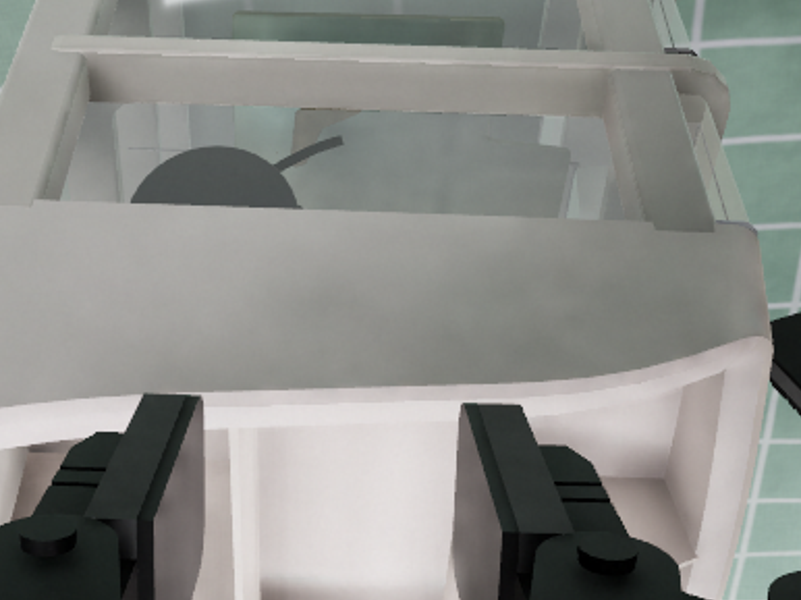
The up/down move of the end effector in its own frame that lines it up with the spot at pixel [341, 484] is 5.6 cm down.
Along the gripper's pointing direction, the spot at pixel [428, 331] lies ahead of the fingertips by 7.5 cm.
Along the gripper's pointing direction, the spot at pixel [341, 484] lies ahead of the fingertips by 13.0 cm.
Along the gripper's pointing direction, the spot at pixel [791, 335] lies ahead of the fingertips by 21.1 cm.
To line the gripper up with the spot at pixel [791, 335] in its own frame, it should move 12.4 cm right and 4.5 cm down.
